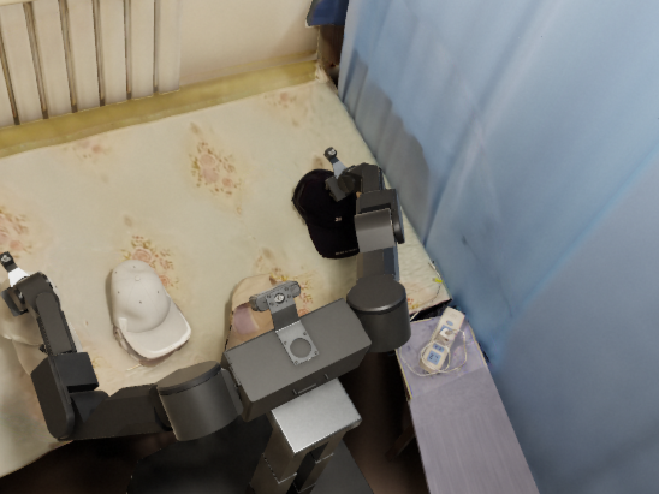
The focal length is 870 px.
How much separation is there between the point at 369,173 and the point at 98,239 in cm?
78.5

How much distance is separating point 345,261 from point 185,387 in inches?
42.21

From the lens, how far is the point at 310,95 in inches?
111.28

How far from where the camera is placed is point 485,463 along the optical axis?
2.350 m

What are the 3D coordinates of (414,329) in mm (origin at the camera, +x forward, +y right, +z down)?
(2511, 246, 240)

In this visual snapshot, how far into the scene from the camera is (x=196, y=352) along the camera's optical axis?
2330 millimetres

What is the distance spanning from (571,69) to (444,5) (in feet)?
1.347

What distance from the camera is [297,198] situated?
2.521 m

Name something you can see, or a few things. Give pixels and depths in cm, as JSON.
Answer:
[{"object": "white power strip", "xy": [455, 319], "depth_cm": 250.2}, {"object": "white cap", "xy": [131, 302], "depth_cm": 223.9}]

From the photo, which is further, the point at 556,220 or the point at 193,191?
the point at 193,191

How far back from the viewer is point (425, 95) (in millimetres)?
2300

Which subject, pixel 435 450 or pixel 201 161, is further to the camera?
pixel 201 161

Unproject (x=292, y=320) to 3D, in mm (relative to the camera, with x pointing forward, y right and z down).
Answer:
(1642, -69, 138)

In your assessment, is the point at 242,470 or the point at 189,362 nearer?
the point at 189,362

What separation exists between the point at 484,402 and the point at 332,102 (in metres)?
1.074

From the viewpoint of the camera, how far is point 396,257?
6.432 feet

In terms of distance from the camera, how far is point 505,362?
2.446 m

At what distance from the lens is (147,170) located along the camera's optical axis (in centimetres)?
257.9
